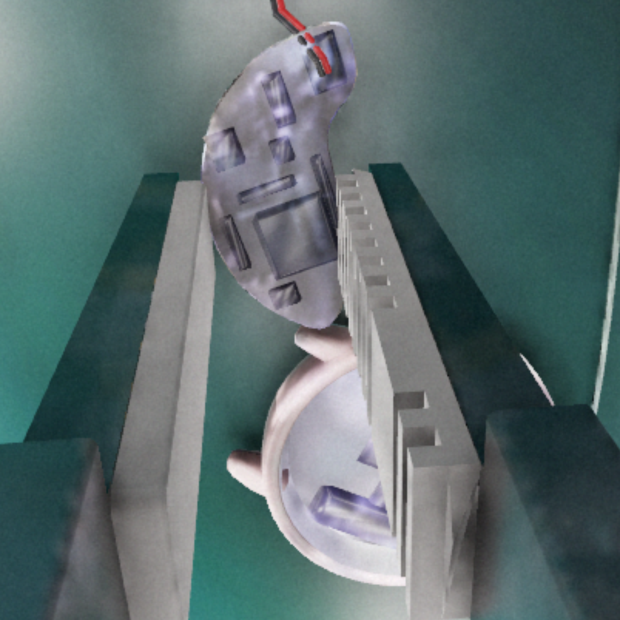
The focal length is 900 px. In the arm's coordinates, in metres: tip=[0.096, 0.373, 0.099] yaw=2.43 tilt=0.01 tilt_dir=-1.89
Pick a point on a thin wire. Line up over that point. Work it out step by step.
Thin wire: pixel (617, 230)
Going straight down, the gripper lands at: (274, 176)
Error right in the picture ≈ 0.045 m
Error up in the picture ≈ -0.009 m
Picture right, in the arm's axes = (cos(yaw), sin(yaw)) = (cos(2.43), sin(2.43)) = (-0.757, 0.653)
Picture up, in the arm's axes = (-sin(yaw), cos(yaw)) = (-0.653, -0.757)
Move = error right × picture right + error up × picture up = 0.045 × (-0.757, 0.653) + (-0.009) × (-0.653, -0.757) = (-0.028, 0.036) m
Target = tip + move = (0.096, 0.373) + (-0.028, 0.036) = (0.068, 0.409) m
Distance to move = √((-0.028)² + 0.036²) = 0.046 m
Lined up before the move (within 0.02 m)? 0.046 ≥ 0.02, so no
